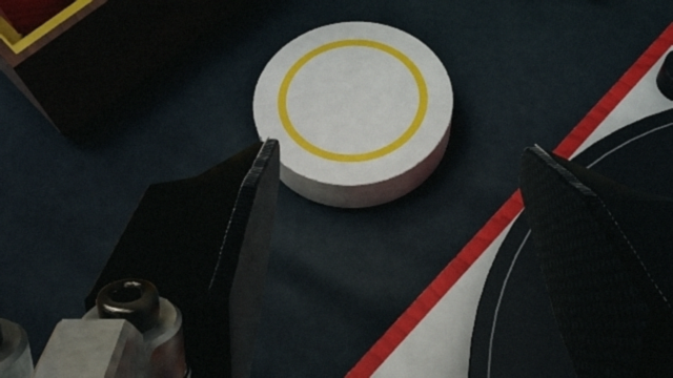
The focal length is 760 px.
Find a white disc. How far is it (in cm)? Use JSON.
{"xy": [328, 95], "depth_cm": 27.6}
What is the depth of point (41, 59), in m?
0.255
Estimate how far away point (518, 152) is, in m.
0.281
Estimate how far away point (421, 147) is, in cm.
26.3
